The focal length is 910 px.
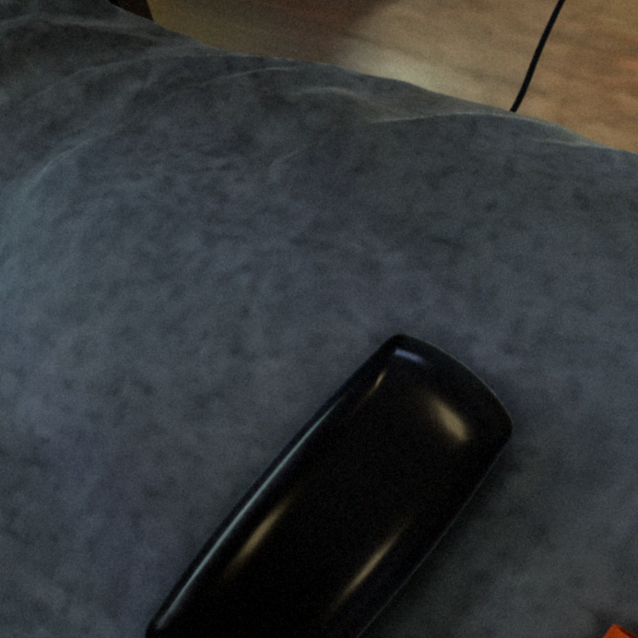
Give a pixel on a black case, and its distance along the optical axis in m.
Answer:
(349, 548), 0.317 m

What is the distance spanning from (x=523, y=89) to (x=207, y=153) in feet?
2.166

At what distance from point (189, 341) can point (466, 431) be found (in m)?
0.129

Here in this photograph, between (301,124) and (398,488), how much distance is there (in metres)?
0.203

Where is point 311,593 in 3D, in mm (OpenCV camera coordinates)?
(-3, 96, 316)

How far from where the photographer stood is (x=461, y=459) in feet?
1.047

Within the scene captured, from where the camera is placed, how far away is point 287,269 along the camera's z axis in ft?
1.296

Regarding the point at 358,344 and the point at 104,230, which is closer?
the point at 358,344

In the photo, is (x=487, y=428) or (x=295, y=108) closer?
(x=487, y=428)

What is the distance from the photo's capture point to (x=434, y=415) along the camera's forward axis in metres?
0.323

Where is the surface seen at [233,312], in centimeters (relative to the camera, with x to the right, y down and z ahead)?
(-3.6, -0.3, 38.9)

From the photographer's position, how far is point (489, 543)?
33.0 centimetres

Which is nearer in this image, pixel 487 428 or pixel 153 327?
pixel 487 428

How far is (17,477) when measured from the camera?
39.0cm

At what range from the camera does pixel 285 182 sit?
42.2cm

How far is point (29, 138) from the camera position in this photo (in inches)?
18.87

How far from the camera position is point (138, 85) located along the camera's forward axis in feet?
1.599
